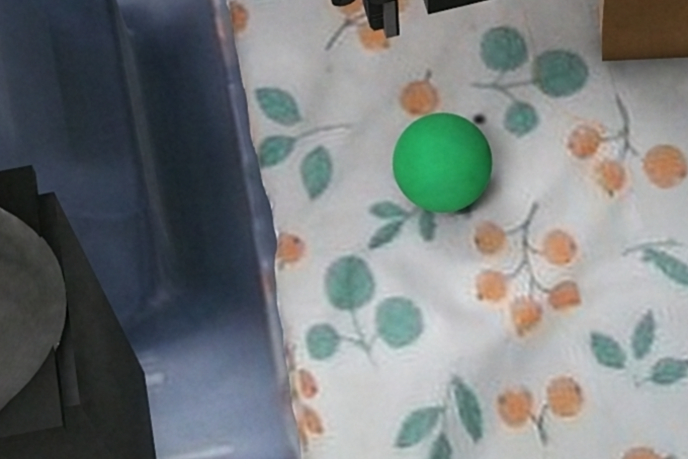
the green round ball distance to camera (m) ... 1.2
